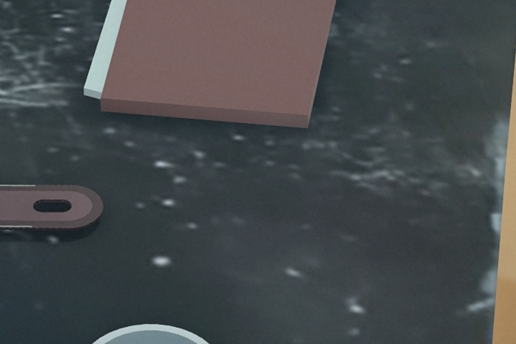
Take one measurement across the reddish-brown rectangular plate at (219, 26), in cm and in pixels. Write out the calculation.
Actual size ≈ 5.3 cm
Opposite edges: (106, 17), (327, 35)
Size in the image = √((327 − 106)² + (35 − 17)²) = 222 px
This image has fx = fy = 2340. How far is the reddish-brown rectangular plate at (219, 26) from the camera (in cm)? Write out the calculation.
Depth = focal length × actual size ÷ size in the image = 2340 × 5.3 ÷ 222 = 55.9 cm
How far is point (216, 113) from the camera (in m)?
0.532
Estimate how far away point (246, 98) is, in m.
0.534
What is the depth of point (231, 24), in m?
0.557
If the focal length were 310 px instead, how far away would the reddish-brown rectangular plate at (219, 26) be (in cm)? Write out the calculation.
Depth = focal length × actual size ÷ size in the image = 310 × 5.3 ÷ 222 = 7.4 cm
